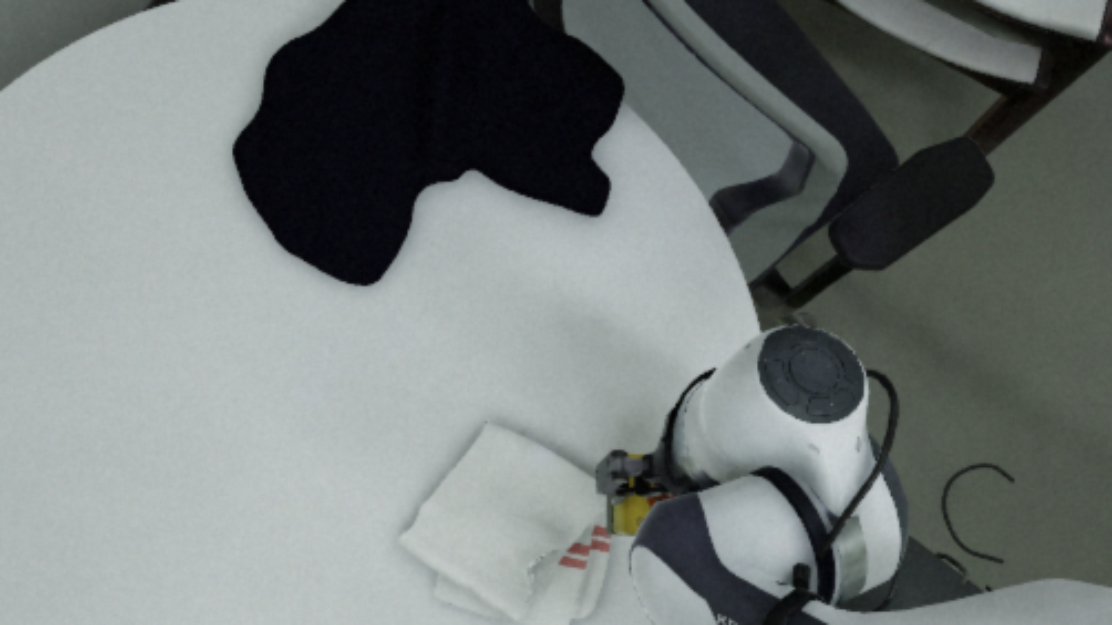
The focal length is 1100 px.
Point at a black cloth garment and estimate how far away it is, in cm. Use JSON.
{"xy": [512, 94], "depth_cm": 113.5}
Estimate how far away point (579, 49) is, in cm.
114.6
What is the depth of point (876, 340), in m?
2.016
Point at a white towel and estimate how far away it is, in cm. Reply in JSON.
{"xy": [526, 566], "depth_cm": 106.1}
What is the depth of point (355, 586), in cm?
107.0
